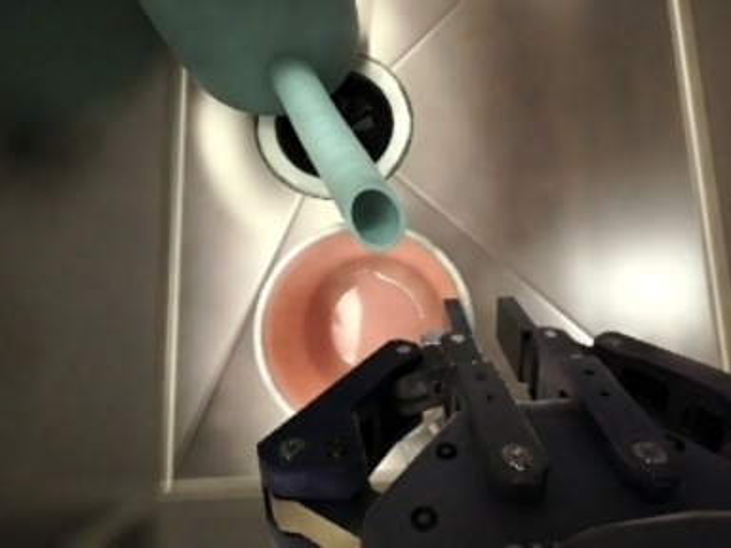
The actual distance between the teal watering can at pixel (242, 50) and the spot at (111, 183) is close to 106mm.
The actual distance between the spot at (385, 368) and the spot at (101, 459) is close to 195mm.
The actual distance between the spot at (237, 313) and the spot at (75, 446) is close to 106mm.
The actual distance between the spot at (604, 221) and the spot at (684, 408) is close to 198mm.
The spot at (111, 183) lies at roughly 235mm from the camera.
